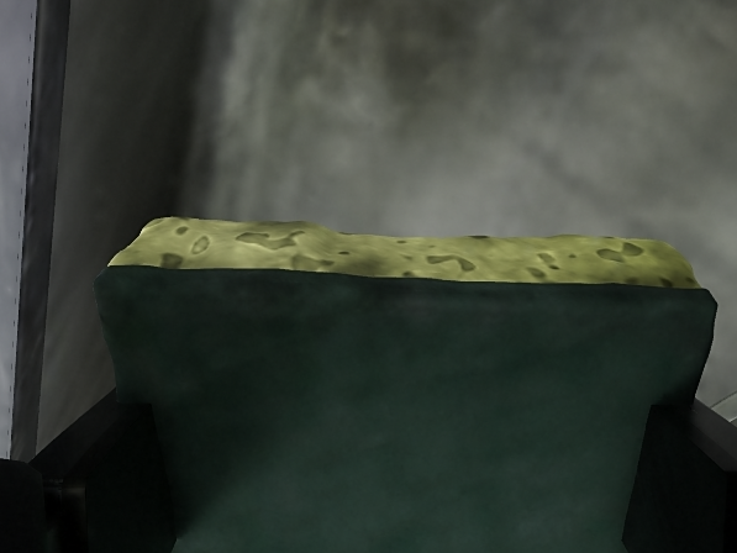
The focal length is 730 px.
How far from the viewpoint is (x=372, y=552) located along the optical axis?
0.102 m

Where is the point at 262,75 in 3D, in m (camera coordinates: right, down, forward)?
(-0.034, -0.065, 0.237)

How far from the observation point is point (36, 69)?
0.103 m

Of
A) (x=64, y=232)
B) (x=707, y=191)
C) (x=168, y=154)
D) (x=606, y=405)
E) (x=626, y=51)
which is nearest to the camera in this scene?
(x=606, y=405)

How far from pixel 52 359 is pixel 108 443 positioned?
0.092 meters

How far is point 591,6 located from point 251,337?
194 mm

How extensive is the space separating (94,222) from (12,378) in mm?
50

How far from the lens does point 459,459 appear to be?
0.093 m

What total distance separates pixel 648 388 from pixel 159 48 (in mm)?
144

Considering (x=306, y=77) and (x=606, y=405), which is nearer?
(x=606, y=405)

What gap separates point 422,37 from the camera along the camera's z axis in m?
0.236

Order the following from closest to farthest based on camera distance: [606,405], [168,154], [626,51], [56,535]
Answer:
[56,535] → [606,405] → [168,154] → [626,51]

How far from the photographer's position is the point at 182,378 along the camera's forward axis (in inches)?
3.45

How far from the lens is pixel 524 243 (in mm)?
94

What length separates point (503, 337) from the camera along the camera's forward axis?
3.30 inches

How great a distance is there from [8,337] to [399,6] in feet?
0.532

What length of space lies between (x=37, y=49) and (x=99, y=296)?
0.137 ft

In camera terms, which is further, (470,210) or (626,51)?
(470,210)

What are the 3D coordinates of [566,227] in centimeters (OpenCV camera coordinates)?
(7.2, -1.8, 26.5)

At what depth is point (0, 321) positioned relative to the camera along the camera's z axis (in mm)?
119

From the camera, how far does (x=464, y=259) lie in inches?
3.48

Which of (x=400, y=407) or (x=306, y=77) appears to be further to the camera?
(x=306, y=77)

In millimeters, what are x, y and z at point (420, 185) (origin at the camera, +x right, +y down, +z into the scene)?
(18, -32, 259)
